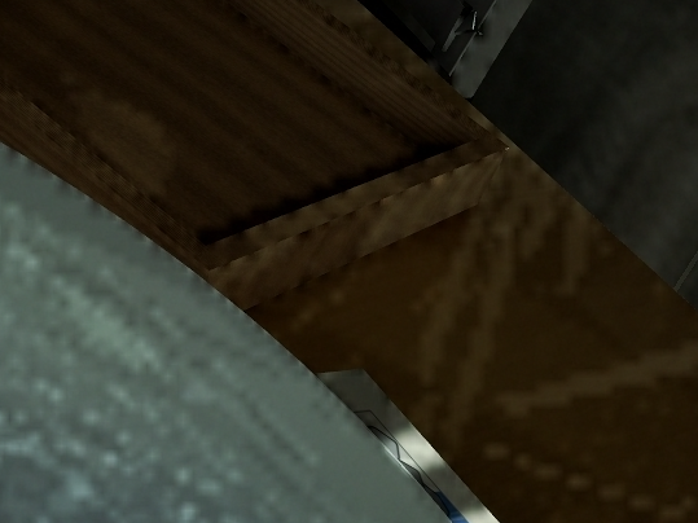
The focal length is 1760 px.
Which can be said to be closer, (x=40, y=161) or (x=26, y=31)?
(x=40, y=161)

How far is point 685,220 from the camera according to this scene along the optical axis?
144.5cm

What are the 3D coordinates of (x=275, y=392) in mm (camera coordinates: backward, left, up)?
(-203, 9, -15)

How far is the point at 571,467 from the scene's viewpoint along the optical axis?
50.7 centimetres

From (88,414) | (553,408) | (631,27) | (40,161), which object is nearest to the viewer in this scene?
(88,414)

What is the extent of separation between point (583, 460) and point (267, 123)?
0.155 m

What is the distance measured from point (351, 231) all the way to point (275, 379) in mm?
327

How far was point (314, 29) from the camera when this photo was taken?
2.044 ft

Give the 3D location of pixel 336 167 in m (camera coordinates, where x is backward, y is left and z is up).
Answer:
(-0.575, 0.004, 0.031)

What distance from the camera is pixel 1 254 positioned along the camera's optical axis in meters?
0.208

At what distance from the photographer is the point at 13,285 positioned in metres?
0.207

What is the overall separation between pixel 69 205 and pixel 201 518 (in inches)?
1.72

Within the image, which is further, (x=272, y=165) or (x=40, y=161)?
(x=272, y=165)

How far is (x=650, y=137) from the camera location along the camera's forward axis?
4.785 feet

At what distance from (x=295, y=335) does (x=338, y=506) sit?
12.21 inches

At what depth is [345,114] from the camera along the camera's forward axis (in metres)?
0.608

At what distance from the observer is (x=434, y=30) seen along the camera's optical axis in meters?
1.344
